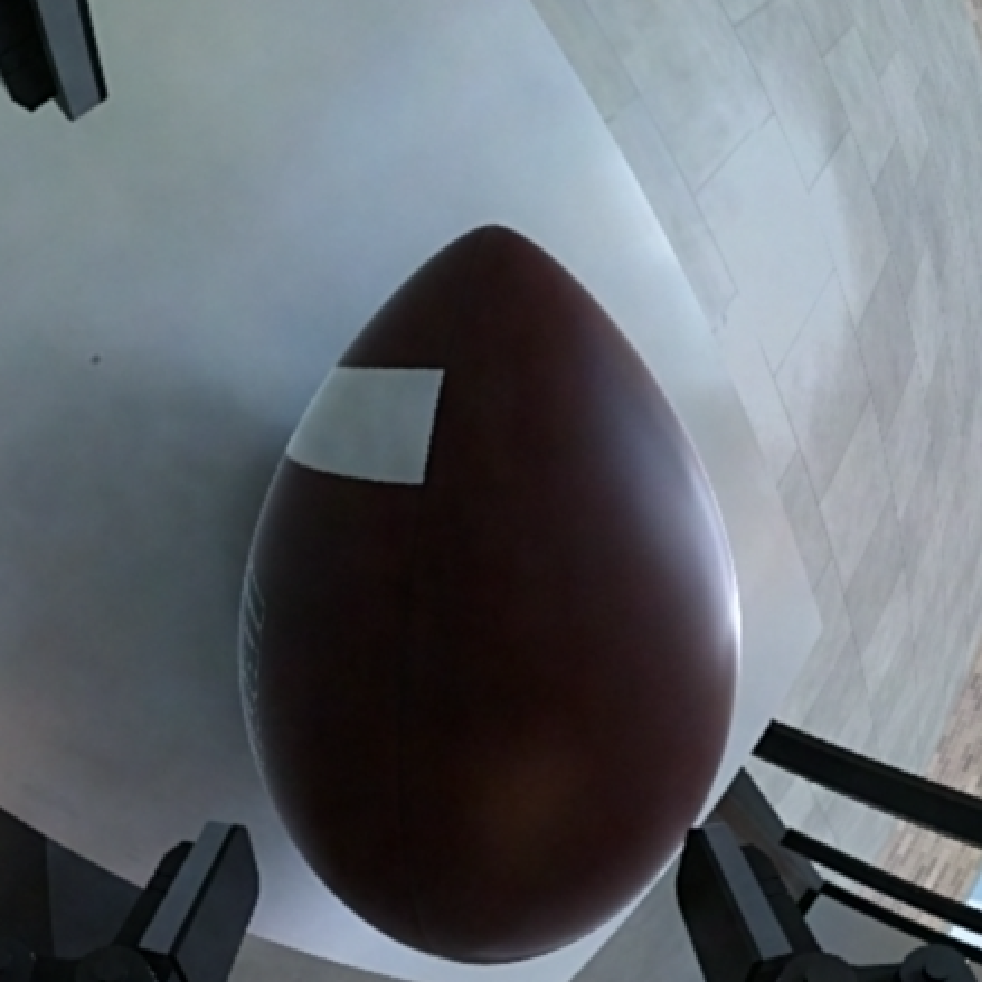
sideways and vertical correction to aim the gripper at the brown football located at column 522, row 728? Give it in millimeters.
11 mm to the right; 28 mm up
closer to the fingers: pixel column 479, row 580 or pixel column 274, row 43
Pixel column 479, row 580
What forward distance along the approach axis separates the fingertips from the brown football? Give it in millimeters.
7 mm
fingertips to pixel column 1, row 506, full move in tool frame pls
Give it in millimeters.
153 mm to the left; 52 mm up; 63 mm forward
